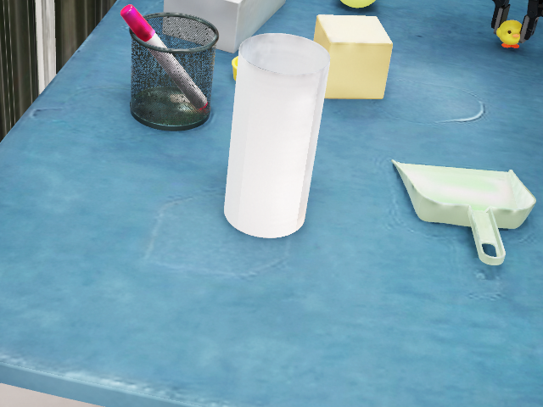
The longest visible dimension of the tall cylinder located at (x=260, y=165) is 7 in.
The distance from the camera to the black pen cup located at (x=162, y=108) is 40 in.
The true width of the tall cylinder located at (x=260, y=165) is 3 in.
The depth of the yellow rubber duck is 48 in.
